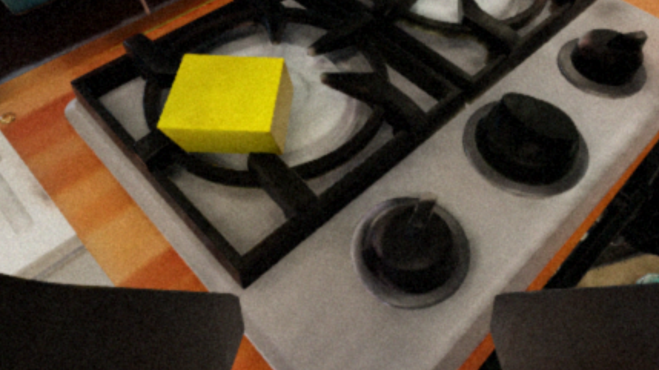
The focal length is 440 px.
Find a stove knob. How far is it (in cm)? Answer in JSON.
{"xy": [412, 241], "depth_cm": 16.7}
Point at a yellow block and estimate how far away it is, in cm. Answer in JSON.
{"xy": [245, 117], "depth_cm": 16.1}
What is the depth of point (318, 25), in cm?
24.2
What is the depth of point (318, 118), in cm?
21.0
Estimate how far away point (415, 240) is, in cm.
16.7
